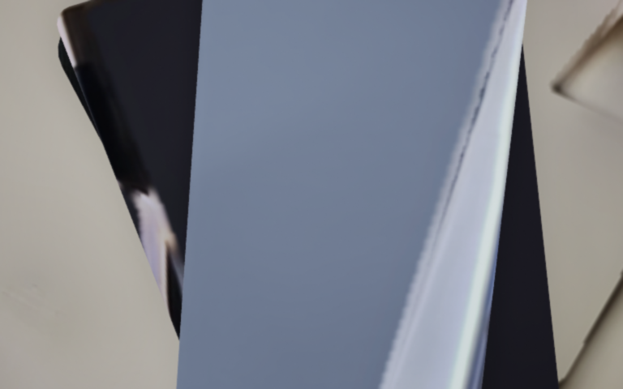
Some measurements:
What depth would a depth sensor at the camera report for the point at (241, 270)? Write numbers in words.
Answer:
One hundred twenty-seven millimetres.
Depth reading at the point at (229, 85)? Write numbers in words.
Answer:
One hundred nineteen millimetres.
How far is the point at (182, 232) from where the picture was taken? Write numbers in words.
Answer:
One hundred thirty-five millimetres.
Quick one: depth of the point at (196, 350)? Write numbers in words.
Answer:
One hundred thirty-one millimetres.
